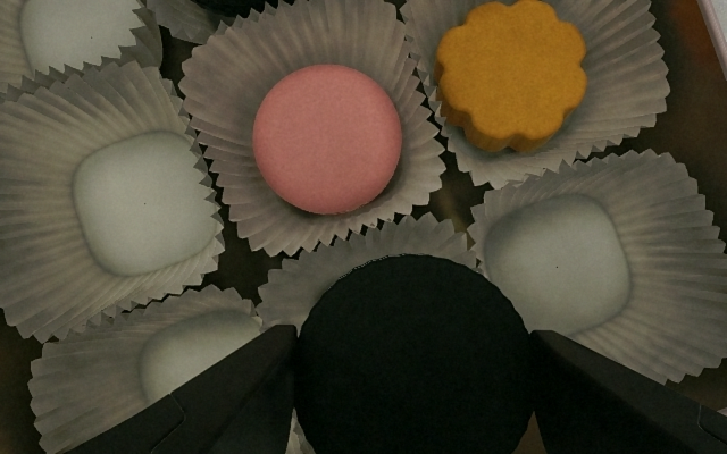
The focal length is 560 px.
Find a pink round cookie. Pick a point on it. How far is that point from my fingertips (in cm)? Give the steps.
Where the fingertips would meet: pixel (407, 353), depth ≈ 10.9 cm
Pink round cookie: pixel (331, 145), depth ≈ 15.1 cm
Forward = object depth - fingertip depth = 15.1 - 10.9 = 4.2 cm
Right of the fingertips ≈ -1.7 cm
Down from the fingertips ≈ -4.6 cm
Total distance = sqrt(forward^2 + right^2 + down^2) = sqrt(4.2^2 + (-1.7)^2 + (-4.6)^2) = 6.5 cm
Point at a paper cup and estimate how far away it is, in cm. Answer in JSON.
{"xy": [101, 261], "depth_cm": 17.0}
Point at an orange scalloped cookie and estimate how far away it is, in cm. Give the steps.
Pixel: (510, 57)
Edge pixels: (463, 127), (556, 15)
Apparent size = sqrt((556 - 463)^2 + (127 - 15)^2) = 146 px
True size ≈ 3.9 cm
Distance = focal length * true size / apparent size = 560 * 3.9 / 146 = 15.0 cm
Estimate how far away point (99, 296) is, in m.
0.158
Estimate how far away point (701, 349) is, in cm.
13.8
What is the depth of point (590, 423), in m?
0.082
